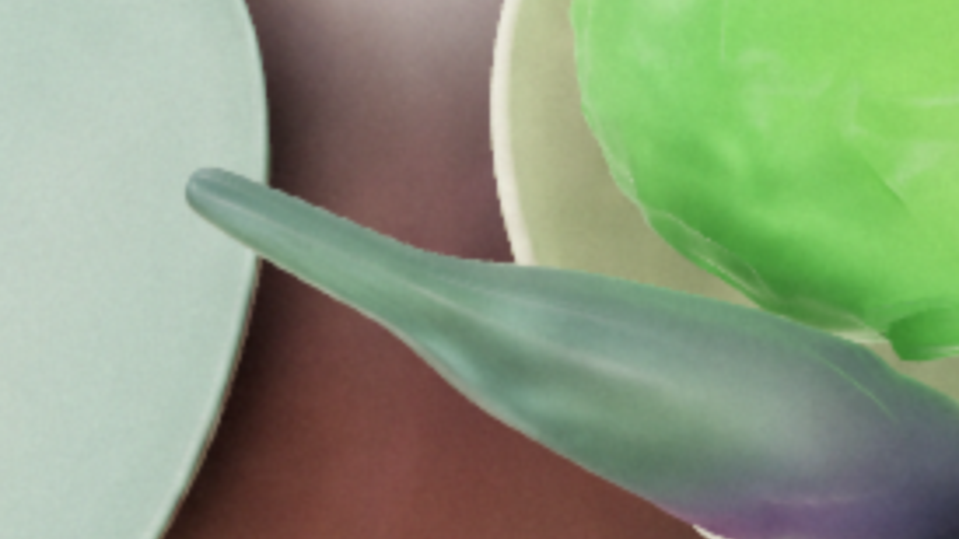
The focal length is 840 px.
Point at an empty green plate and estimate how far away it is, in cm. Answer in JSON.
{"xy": [78, 348], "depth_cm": 18.8}
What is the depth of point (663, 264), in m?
0.157
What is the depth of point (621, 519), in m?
0.153
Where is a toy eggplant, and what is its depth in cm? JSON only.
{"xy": [726, 397], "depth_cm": 6.6}
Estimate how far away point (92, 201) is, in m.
0.207
